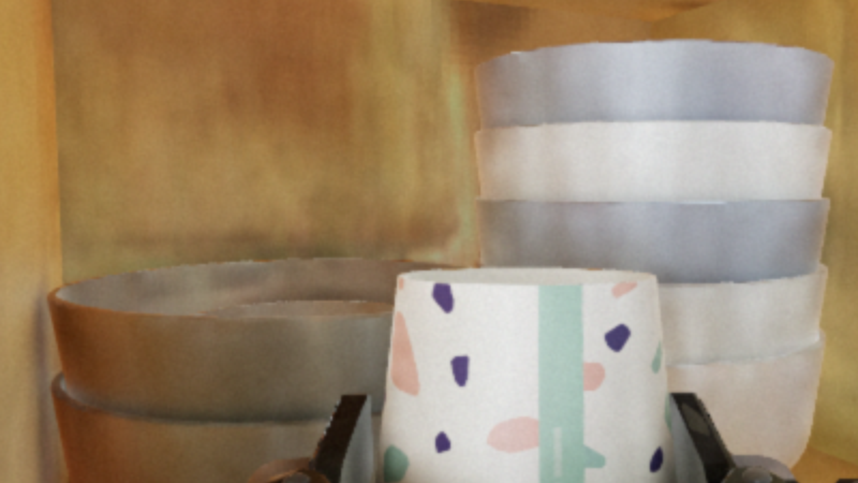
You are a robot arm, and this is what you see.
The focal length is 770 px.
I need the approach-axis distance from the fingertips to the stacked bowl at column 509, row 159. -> 15.7 centimetres
